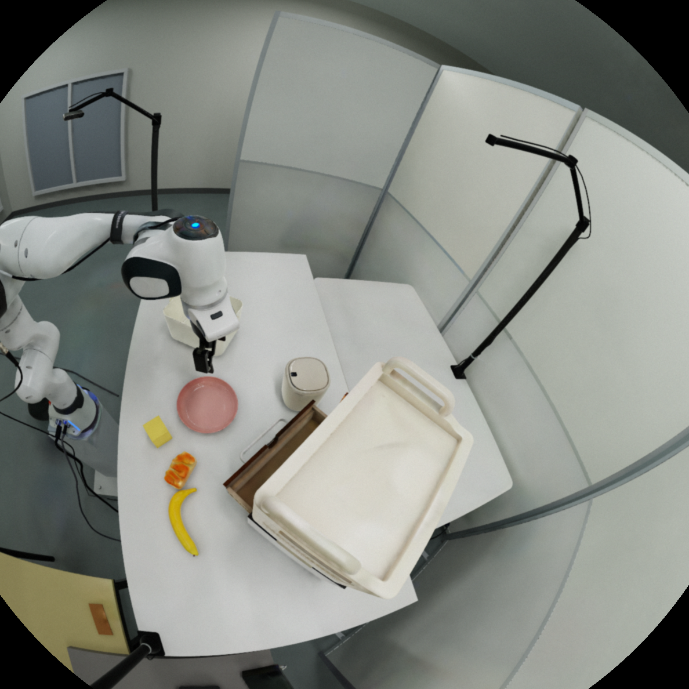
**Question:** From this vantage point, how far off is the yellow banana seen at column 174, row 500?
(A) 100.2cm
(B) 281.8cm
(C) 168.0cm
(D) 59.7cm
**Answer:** D

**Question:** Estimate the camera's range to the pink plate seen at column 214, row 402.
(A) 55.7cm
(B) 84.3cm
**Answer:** B

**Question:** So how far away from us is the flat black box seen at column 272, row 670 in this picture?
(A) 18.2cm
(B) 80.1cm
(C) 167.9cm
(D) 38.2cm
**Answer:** D

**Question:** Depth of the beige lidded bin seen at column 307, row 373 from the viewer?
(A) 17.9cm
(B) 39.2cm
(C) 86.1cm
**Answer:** C

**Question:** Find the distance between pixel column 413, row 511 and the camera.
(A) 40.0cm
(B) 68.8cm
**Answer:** A

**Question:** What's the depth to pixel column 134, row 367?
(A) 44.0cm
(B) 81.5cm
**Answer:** B

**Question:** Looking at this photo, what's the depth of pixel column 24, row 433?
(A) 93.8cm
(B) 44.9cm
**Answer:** A

